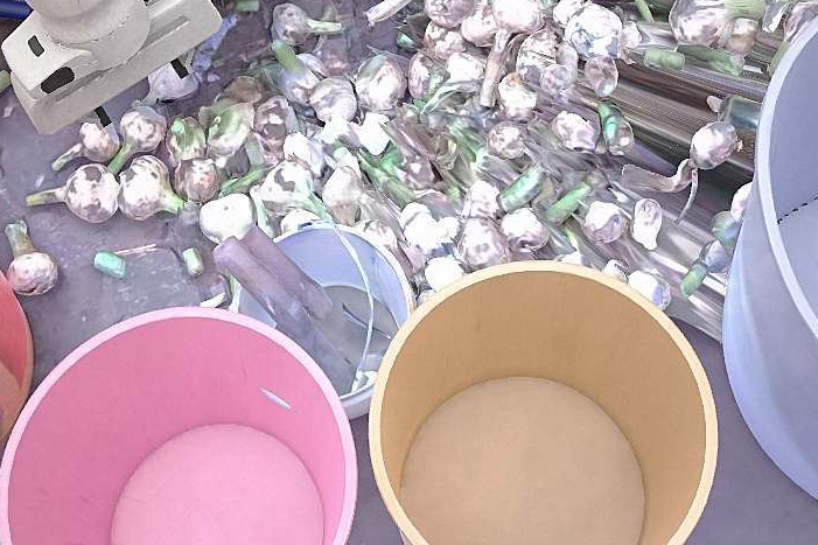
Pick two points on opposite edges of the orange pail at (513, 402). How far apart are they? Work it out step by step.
Real size ~ 28.0 cm
Opposite edges: (369, 402), (714, 402)
Size in the image = 714 - 369 = 345 px
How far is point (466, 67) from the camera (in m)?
1.499
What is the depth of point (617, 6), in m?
1.435
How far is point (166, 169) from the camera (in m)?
1.571
